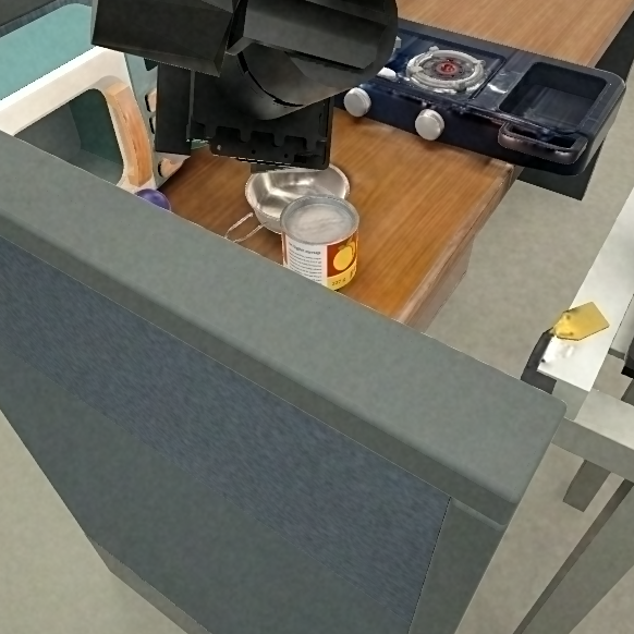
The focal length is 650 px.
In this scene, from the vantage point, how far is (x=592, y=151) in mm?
650

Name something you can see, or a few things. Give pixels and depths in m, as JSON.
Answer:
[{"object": "dark blue toy stove", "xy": [477, 96], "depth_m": 0.670}]

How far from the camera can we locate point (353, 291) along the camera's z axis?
21.59 inches

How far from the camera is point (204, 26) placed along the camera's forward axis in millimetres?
250

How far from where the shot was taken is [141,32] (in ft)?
0.809

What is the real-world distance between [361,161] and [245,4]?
0.430m

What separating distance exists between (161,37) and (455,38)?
0.594 m

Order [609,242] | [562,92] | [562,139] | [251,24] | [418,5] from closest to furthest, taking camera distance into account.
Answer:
[251,24]
[609,242]
[562,139]
[562,92]
[418,5]

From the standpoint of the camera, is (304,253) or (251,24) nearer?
(251,24)

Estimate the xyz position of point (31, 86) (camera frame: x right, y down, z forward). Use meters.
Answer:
(-0.212, -0.171, 0.482)

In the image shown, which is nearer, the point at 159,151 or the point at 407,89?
the point at 159,151

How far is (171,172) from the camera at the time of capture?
64.3 centimetres

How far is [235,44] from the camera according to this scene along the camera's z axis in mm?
261

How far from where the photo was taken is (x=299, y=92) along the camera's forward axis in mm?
290

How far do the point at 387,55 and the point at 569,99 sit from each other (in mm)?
520

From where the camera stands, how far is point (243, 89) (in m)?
0.326

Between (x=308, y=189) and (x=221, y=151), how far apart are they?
28.2 centimetres

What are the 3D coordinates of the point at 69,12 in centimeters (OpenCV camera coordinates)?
(-21.6, -26.5, 56.6)
